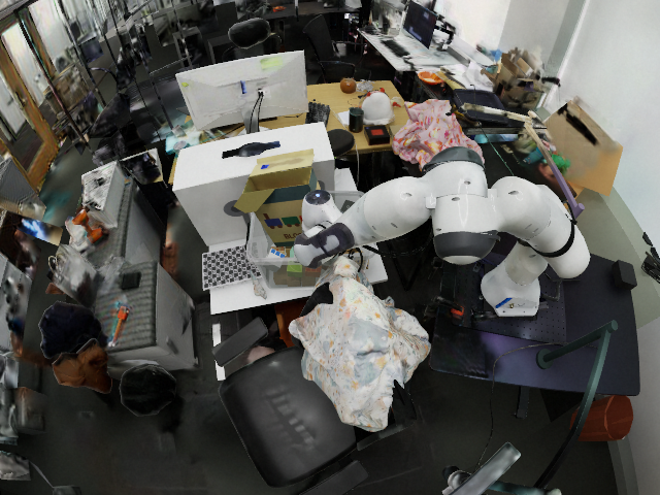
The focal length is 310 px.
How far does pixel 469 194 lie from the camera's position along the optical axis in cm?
47.6

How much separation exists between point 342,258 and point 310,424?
26.09 inches

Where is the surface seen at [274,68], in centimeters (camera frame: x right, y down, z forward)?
(-25.5, -82.6, 124.7)

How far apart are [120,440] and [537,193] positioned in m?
2.376

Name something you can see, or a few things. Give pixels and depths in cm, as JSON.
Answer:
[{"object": "dark cup", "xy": [353, 122], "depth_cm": 155.7}, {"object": "white dome", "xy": [373, 100], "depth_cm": 151.4}, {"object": "cloth", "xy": [368, 329], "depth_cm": 68.4}, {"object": "black office chair", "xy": [288, 455], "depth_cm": 95.5}]

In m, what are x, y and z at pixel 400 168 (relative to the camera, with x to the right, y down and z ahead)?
(0.386, -0.431, 1.619)

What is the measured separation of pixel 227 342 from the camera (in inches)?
39.38

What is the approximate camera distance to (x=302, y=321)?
33.99 inches

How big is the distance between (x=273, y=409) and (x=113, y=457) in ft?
4.664

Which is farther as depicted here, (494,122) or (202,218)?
(494,122)

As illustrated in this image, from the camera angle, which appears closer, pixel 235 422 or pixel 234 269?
pixel 235 422

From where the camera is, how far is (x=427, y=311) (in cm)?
96.6

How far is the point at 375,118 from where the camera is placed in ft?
5.161

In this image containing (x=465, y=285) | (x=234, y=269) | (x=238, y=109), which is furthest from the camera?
(x=238, y=109)

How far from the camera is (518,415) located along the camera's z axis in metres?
1.384

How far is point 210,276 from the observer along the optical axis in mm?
1248

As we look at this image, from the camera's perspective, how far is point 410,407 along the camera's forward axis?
24.90 inches

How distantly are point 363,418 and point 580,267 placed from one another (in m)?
0.610
